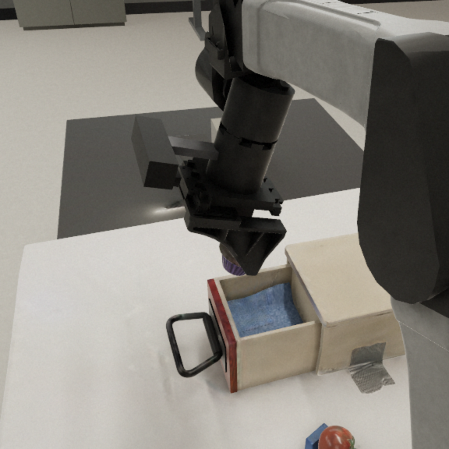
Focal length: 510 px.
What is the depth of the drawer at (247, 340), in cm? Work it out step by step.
True span ≈ 14.2 cm
Edges: (229, 275), (259, 384)
Apparent span = sqrt((259 - 229)^2 + (384 - 275)^2) = 113 px
Depth = focal length * true span / apparent span = 510 * 14.2 / 113 = 64.1 cm
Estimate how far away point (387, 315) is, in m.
0.609
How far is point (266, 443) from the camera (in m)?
0.576
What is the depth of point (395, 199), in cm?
24.1
